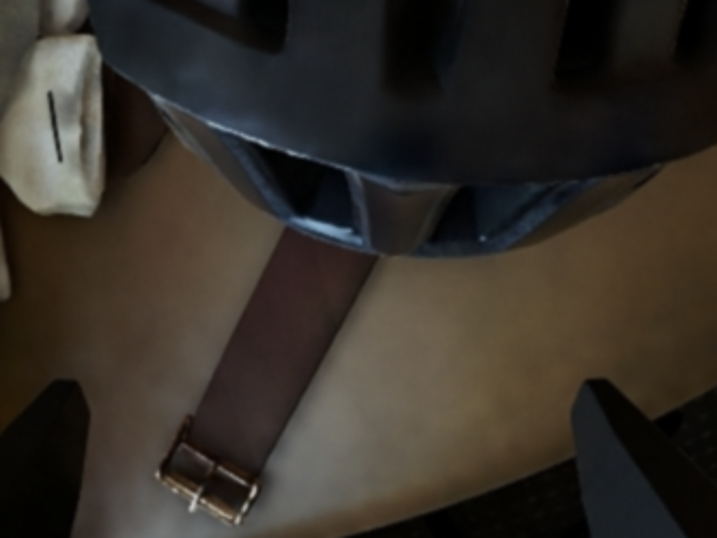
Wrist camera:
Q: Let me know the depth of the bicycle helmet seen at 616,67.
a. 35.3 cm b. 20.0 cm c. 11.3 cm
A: c. 11.3 cm
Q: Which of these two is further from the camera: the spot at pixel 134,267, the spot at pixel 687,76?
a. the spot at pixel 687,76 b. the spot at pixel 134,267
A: b. the spot at pixel 134,267
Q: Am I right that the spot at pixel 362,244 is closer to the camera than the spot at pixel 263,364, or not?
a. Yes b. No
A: a. Yes
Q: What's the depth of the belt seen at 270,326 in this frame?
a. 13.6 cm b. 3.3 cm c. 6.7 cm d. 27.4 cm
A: d. 27.4 cm
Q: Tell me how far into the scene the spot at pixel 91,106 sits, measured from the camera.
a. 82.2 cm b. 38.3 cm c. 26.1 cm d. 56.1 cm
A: c. 26.1 cm
